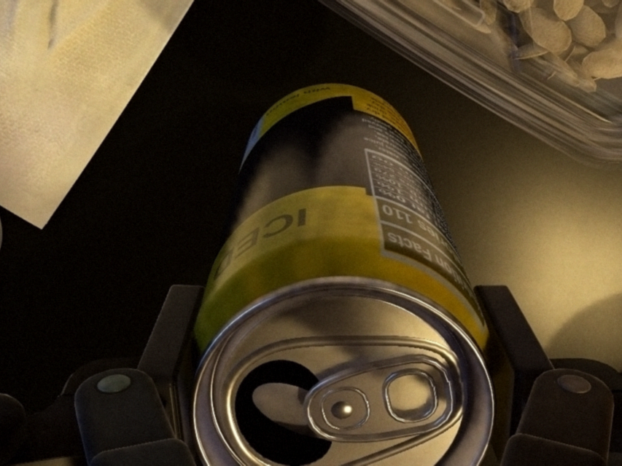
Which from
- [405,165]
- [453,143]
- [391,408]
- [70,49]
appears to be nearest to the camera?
[391,408]

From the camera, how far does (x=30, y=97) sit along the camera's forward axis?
319 millimetres

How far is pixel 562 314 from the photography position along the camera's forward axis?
0.362 metres

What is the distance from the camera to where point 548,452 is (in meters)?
0.096

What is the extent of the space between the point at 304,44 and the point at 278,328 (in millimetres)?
205

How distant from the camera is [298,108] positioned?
0.741 feet

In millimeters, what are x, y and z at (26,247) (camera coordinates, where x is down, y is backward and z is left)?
(6, -355, 126)

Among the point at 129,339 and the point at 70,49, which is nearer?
the point at 70,49

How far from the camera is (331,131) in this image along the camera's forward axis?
198mm

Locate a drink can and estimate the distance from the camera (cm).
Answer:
[327, 204], 15.2 cm

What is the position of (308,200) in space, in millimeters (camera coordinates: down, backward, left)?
(-6, -155, 1)

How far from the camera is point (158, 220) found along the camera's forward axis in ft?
1.144

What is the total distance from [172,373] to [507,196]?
0.239 metres

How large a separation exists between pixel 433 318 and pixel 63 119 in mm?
232

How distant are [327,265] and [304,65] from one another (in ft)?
0.663

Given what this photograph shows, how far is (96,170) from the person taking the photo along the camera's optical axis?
0.340 metres

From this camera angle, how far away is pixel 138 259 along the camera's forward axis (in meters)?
0.356

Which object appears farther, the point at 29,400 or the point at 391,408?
the point at 29,400
